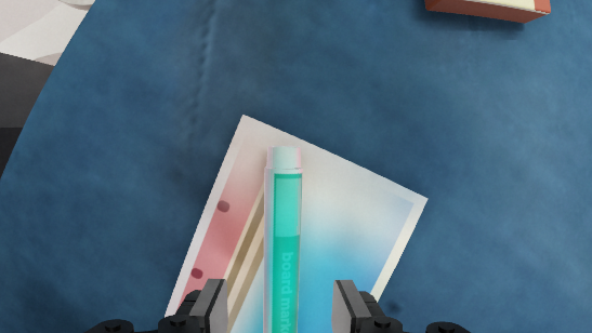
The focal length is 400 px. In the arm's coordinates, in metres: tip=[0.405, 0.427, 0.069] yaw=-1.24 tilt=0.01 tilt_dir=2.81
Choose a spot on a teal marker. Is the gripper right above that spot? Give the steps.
Teal marker: pixel (279, 271)
Where the gripper would land: (280, 289)
Offset right in the picture ≈ -0.001 m
Offset up in the picture ≈ 0.008 m
Picture right, in the arm's axes = (cos(yaw), sin(yaw)) = (cos(-1.24), sin(-1.24)) = (0.325, -0.946)
Picture up, in the arm's axes = (-sin(yaw), cos(yaw)) = (0.946, 0.325)
Move = offset right × picture right + offset up × picture up = -0.001 × (0.325, -0.946) + 0.008 × (0.946, 0.325) = (0.007, 0.004) m
Target = tip + move = (0.405, 0.427) + (0.007, 0.004) = (0.412, 0.431) m
Length of the move = √(0.007² + 0.004²) = 0.008 m
Lined up (within 0.02 m)? 0.008 < 0.02, so yes
